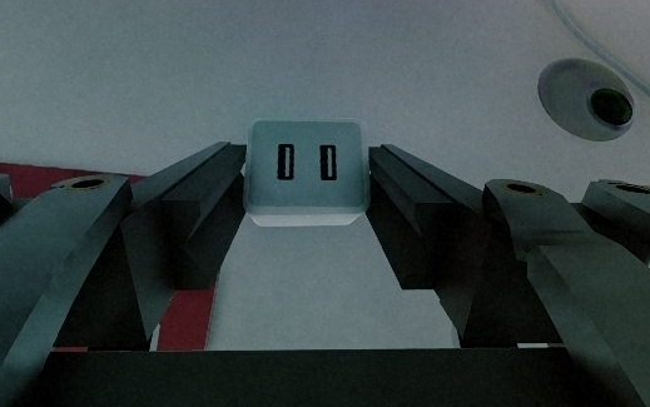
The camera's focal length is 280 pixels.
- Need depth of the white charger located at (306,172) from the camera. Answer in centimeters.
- Approximately 9.1 cm.
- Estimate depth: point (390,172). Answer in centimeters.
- I'd say 7.6 cm.
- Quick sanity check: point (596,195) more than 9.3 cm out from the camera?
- Nope
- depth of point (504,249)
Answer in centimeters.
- 4.6 cm, roughly.
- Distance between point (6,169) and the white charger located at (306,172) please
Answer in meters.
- Roughly 0.207 m in a straight line.
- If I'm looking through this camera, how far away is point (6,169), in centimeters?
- Its depth is about 16.4 cm.
